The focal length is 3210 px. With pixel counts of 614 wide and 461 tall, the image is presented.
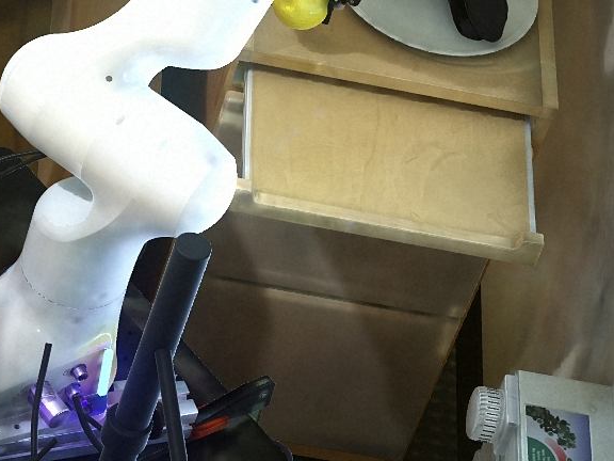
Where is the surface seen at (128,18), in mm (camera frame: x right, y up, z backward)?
(-169, 200, -3035)

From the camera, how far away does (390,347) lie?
13.623 feet

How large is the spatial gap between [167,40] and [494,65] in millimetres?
941

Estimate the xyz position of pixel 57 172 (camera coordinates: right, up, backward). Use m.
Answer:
(-0.290, 0.067, -3.727)

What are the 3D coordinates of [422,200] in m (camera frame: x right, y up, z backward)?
(0.135, 0.036, -3.755)

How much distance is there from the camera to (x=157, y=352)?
273.5cm

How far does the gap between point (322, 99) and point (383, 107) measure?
7.5cm

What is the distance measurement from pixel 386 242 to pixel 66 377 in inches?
33.83

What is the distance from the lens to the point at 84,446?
3287 mm

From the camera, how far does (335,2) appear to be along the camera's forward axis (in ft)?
12.256

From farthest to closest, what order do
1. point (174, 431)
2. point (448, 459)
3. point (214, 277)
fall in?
point (448, 459), point (214, 277), point (174, 431)

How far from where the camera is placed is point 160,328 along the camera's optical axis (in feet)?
8.915

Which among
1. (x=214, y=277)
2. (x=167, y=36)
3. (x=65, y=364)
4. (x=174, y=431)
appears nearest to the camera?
(x=174, y=431)

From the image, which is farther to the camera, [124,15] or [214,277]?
[214,277]

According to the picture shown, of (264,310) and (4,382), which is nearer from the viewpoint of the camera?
(4,382)

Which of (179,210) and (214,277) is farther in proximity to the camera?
(214,277)

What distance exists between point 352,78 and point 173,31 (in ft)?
2.737

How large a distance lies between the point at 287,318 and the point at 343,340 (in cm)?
8.4

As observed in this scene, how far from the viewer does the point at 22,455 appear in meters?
3.257

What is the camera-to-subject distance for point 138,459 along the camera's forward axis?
3.317 meters

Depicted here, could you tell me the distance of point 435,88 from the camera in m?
3.837

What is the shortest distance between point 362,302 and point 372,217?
401mm

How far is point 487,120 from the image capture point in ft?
12.713
